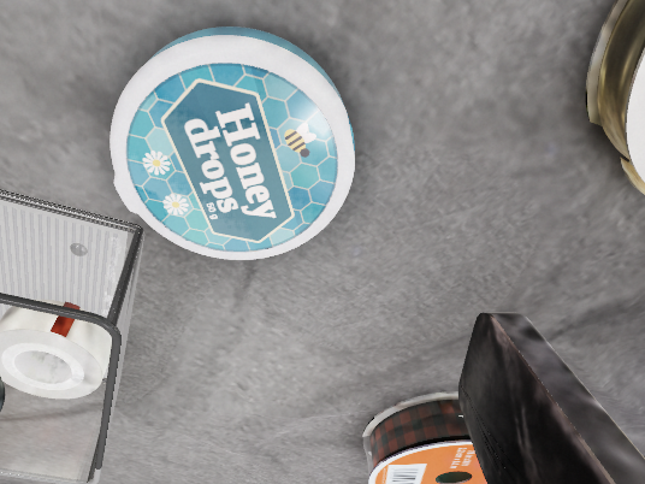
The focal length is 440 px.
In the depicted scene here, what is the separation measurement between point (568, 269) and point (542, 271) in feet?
0.035

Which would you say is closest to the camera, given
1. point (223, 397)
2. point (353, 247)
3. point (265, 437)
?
point (353, 247)

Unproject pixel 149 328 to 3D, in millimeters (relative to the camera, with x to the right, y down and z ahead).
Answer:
(-87, 43, 209)

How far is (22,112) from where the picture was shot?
0.135 m

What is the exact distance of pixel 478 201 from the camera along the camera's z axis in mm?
175

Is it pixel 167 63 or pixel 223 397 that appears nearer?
pixel 167 63

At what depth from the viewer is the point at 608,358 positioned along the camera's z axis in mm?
237

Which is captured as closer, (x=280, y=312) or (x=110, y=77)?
(x=110, y=77)

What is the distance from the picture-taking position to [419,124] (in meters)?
0.151

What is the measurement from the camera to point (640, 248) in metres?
0.194

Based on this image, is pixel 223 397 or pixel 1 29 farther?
pixel 223 397

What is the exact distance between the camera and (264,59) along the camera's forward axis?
115 millimetres

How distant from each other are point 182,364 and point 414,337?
0.122 meters

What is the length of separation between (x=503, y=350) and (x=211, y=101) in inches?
3.78

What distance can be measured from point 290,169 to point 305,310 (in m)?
0.089

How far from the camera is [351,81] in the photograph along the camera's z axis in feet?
0.462

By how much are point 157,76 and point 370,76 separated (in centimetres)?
6.5

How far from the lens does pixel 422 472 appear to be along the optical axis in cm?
26.0

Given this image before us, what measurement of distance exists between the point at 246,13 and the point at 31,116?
8.0 cm

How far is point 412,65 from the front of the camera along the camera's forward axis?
0.456 ft

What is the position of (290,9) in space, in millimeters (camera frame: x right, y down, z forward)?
(-10, -67, 127)

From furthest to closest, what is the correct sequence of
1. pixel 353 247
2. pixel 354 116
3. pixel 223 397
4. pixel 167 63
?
1. pixel 223 397
2. pixel 353 247
3. pixel 354 116
4. pixel 167 63

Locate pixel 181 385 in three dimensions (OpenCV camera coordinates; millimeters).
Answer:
(-81, 82, 239)
